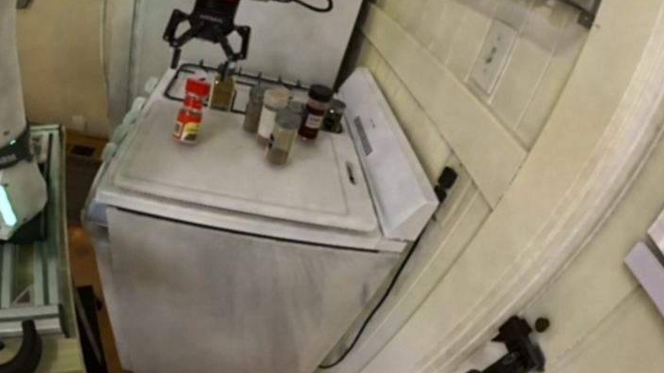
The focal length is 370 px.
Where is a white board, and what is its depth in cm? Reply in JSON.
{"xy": [245, 180], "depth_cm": 62.2}
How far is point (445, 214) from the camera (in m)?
0.61
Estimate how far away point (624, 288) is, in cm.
32.0
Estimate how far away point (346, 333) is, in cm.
92.9
